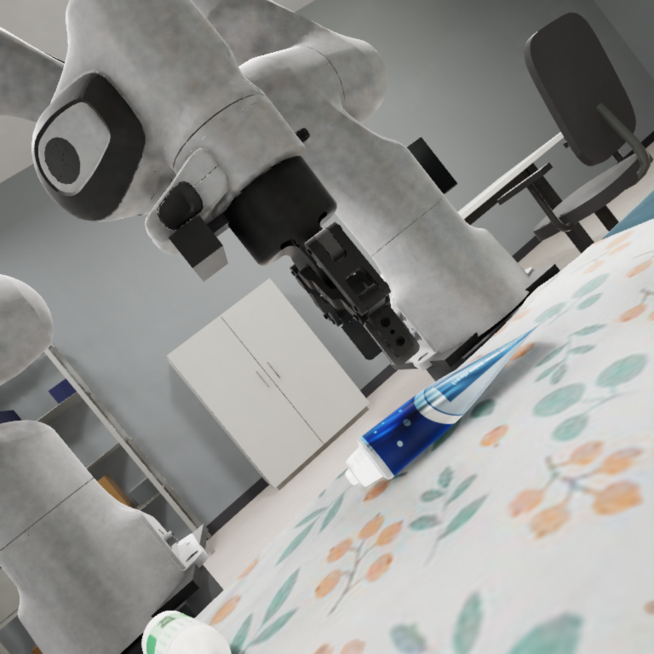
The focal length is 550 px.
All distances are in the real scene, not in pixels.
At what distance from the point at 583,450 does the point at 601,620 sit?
102mm

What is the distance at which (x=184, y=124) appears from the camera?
1.210 ft

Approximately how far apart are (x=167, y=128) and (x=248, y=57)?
329 millimetres

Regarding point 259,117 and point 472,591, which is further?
point 259,117

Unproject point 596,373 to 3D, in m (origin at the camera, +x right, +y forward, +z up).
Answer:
(0.160, 0.325, -0.027)

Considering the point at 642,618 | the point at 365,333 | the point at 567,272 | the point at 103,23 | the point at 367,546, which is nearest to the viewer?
the point at 642,618

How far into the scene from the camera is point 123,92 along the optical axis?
37.7 cm

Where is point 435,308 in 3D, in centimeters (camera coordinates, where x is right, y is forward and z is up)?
(12.0, 60.7, 2.0)

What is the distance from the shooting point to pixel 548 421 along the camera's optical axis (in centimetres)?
31.5

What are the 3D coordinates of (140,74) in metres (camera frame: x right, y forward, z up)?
(-0.124, 0.365, 0.168)

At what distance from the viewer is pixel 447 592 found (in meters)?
0.241

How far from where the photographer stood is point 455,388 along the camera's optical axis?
40.5cm

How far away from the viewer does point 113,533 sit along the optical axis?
53.6 centimetres

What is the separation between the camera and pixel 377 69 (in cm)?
65.9

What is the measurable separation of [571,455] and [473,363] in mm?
154

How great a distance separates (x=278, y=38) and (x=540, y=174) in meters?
1.770

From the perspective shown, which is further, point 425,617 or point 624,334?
point 624,334

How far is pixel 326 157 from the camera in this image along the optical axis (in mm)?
584

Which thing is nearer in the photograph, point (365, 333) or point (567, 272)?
point (365, 333)

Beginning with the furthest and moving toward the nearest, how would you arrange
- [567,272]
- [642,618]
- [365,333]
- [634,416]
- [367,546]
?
[567,272] > [365,333] > [367,546] > [634,416] > [642,618]

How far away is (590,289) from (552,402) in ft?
0.598

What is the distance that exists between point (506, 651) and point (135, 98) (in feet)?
1.241

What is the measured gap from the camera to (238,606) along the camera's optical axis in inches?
15.65
